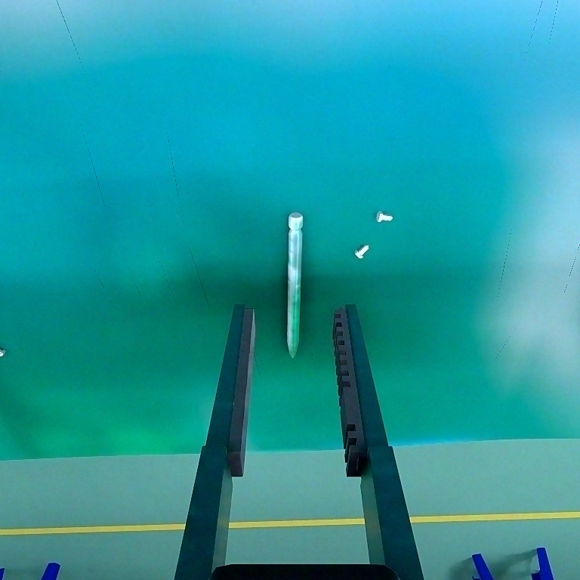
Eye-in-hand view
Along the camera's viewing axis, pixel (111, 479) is 69in out.
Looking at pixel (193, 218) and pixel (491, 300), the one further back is pixel (491, 300).
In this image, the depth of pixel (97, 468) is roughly 66in.
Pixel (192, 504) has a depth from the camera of 4in.
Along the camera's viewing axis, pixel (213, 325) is 7in out.
